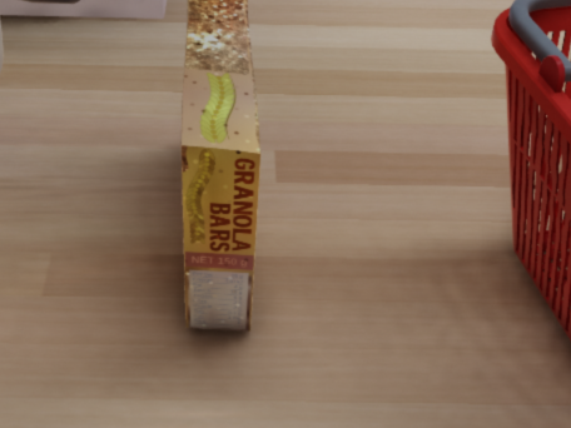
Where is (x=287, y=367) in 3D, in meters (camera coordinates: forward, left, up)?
(0.423, -0.001, -0.077)

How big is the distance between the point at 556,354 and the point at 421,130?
19.6cm

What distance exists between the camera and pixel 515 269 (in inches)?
19.02

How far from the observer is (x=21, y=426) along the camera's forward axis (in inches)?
15.29

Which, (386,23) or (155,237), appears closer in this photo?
(155,237)

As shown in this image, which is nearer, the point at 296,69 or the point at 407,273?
the point at 407,273

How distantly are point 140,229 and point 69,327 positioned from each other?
81mm

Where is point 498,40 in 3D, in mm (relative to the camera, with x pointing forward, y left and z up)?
(402, -101, 82)

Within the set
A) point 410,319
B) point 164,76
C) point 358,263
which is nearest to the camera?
point 410,319

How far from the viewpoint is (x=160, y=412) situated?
0.40m

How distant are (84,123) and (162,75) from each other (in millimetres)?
77

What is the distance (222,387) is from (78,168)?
0.19 m

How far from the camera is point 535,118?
0.41 meters

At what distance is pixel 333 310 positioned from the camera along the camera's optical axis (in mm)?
452

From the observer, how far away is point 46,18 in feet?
2.18

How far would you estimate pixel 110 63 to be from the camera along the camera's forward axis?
0.62m

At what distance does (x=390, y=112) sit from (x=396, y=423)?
0.26m

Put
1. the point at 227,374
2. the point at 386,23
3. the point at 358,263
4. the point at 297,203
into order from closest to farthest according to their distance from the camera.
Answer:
the point at 227,374 < the point at 358,263 < the point at 297,203 < the point at 386,23

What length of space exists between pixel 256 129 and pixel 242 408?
5.34 inches

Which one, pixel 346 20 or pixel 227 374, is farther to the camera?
pixel 346 20

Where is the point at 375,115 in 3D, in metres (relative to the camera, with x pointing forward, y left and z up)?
(0.588, -0.063, 0.069)

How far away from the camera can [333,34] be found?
2.190 ft

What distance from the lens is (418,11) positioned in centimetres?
70.1
